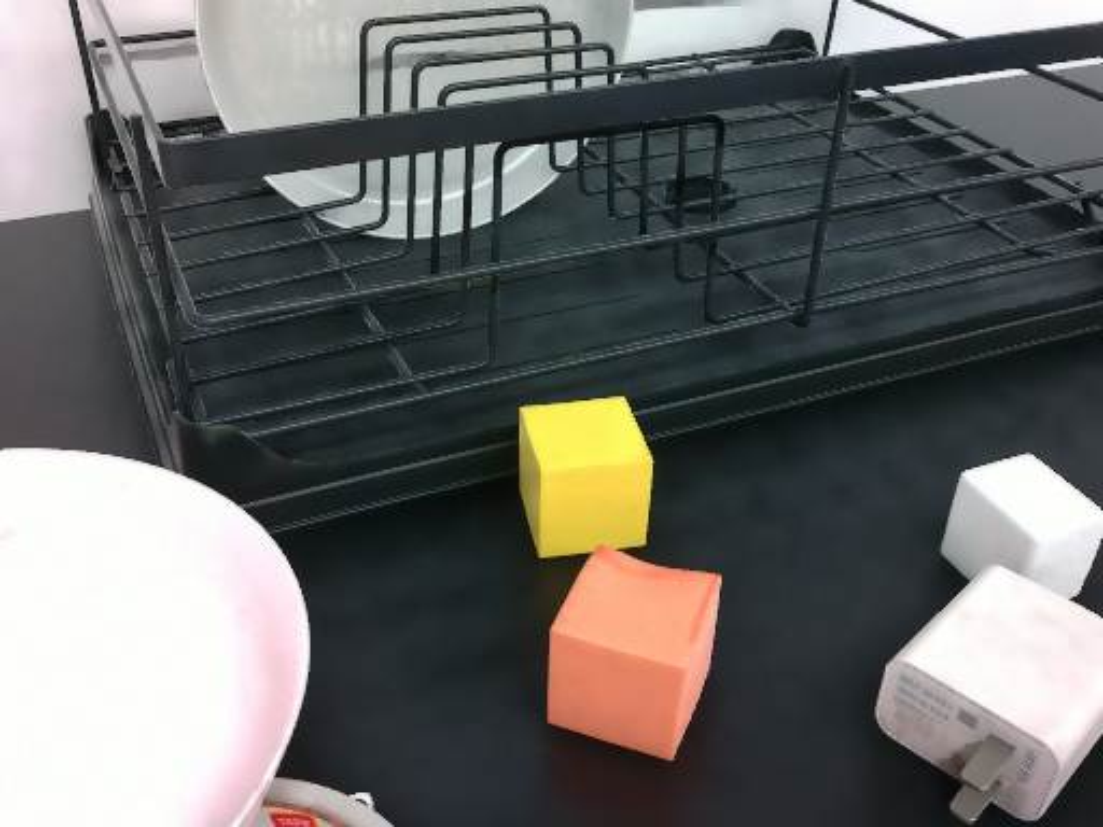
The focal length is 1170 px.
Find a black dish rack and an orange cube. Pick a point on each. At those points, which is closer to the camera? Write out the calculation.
Black dish rack: at (505, 123), depth ≈ 32.6 cm
Orange cube: at (630, 666), depth ≈ 28.5 cm
Comparison: 28.5 < 32.6
Closer: orange cube
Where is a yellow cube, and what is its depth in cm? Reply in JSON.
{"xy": [576, 487], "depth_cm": 34.8}
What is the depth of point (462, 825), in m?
0.282
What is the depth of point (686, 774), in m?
0.296
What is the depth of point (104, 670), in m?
0.293
